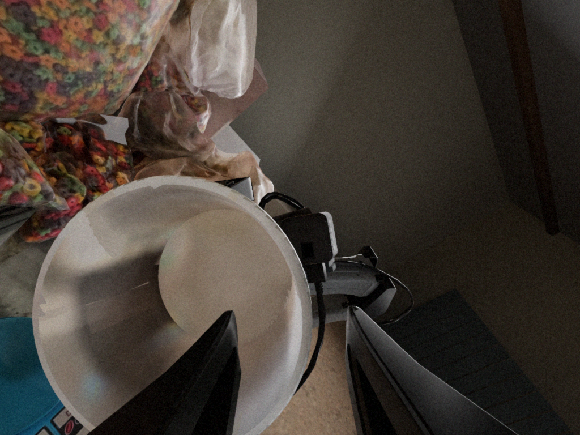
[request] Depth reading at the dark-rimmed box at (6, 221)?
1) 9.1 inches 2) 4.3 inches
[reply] 1
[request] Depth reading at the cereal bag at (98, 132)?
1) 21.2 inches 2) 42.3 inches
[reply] 1
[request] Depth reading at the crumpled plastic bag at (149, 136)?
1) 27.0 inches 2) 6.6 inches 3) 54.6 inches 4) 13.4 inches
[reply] 1
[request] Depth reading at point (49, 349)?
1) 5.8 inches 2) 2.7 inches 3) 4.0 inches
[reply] 3
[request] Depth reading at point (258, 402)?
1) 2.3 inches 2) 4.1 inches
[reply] 2
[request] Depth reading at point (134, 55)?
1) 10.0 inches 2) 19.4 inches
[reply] 2
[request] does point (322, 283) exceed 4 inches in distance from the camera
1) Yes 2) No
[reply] 1
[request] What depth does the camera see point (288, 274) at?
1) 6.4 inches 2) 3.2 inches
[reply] 1
